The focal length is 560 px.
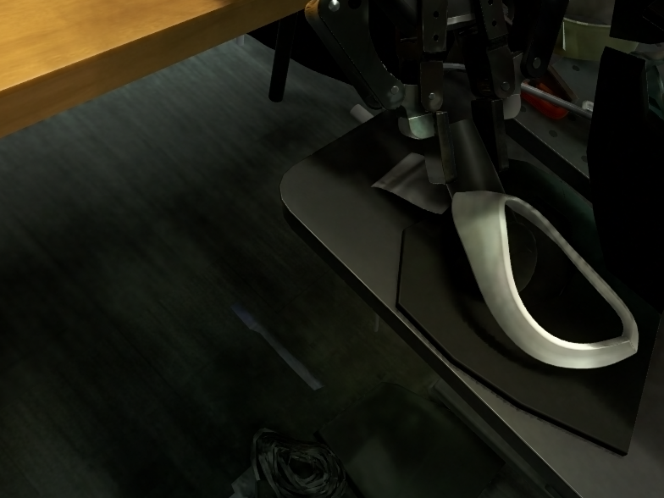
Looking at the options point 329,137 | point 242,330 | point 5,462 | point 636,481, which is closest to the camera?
point 636,481

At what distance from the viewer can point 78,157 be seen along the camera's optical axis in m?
1.29

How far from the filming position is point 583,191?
0.33m

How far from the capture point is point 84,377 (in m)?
1.04

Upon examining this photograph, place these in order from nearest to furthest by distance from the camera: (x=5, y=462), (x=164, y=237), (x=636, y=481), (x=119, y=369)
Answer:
(x=636, y=481) → (x=5, y=462) → (x=119, y=369) → (x=164, y=237)

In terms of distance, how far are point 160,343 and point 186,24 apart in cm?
87.6

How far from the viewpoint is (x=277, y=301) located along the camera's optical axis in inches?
47.21

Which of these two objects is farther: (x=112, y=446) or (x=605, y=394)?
(x=112, y=446)

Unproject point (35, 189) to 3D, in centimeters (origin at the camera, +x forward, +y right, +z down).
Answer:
(122.9, -62.6, -12.8)

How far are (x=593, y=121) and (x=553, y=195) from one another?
6.8cm

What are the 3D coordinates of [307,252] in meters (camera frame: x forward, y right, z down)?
(1.278, -0.056, 0.008)

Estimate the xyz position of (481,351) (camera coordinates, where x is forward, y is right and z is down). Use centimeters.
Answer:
(25.5, 6.9, 4.7)

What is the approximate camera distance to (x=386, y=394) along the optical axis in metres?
1.09

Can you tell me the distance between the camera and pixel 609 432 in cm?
24.6

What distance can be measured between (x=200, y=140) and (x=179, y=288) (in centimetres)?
41.2

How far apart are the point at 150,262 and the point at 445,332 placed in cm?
102.7

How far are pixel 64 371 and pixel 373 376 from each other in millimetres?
573

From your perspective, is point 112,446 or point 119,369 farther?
point 119,369

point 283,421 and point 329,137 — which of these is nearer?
point 283,421

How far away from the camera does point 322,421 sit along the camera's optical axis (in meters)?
1.08

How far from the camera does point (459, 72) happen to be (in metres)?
0.37

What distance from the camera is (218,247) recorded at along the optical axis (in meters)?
1.24

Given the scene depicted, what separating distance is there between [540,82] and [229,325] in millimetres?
908
